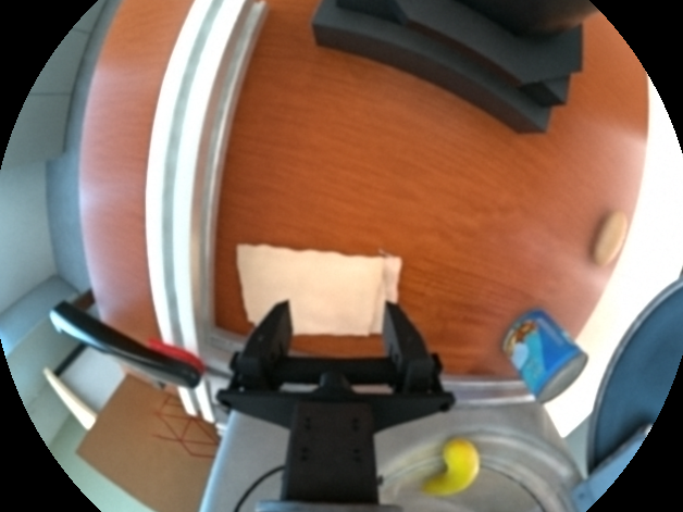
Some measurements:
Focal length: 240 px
**How much farther away does the blue soup can @ column 534, row 337 sit than the yellow banana @ column 464, row 459 in cm?**
3.5 cm

**What depth would a depth sensor at the camera report for the surface at column 612, row 197 in cm?**
14.4 cm

**Based on this photo, what's the distance between the yellow banana @ column 464, row 459 and the blue soup can @ column 534, row 337 in cm?**
12.7 cm

